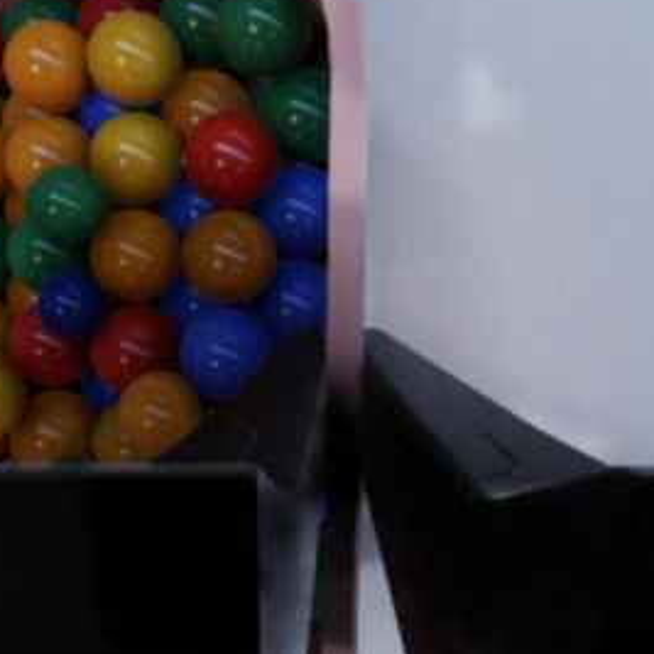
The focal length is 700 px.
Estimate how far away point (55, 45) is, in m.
0.130
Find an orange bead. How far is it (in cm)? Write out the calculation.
Location: (52, 86)
Opposite edges: (39, 20), (56, 112)
Size in the image = sqrt((56 - 39)^2 + (112 - 20)^2) = 94 px
Actual size: about 1.7 cm
Distance from the camera = focal length * actual size / size in the image = 700 * 1.7 / 94 = 12.7 cm
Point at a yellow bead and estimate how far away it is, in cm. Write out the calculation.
Location: (133, 69)
Opposite edges: (112, 15), (156, 102)
Size in the image = sqrt((156 - 112)^2 + (102 - 15)^2) = 97 px
Actual size: about 1.7 cm
Distance from the camera = focal length * actual size / size in the image = 700 * 1.7 / 97 = 12.3 cm
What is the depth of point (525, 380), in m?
0.166
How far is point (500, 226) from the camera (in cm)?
16.2
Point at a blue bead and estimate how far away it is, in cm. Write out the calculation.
Location: (79, 295)
Opposite edges: (36, 303), (107, 303)
Size in the image = 107 - 36 = 71 px
Actual size: about 1.2 cm
Distance from the camera = focal length * actual size / size in the image = 700 * 1.2 / 71 = 11.8 cm
